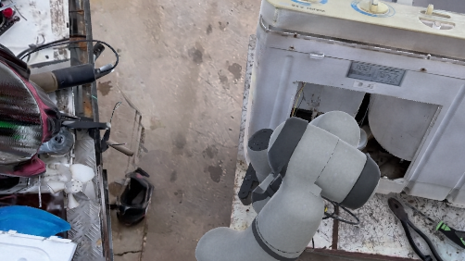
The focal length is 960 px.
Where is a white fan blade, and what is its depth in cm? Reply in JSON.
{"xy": [83, 180], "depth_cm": 247.1}
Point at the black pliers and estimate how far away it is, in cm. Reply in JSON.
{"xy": [405, 219], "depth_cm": 256.9}
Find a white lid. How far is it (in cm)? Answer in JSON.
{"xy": [37, 255], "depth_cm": 239.3}
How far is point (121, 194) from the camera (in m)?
3.400
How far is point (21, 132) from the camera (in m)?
2.379
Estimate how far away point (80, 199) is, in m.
2.495
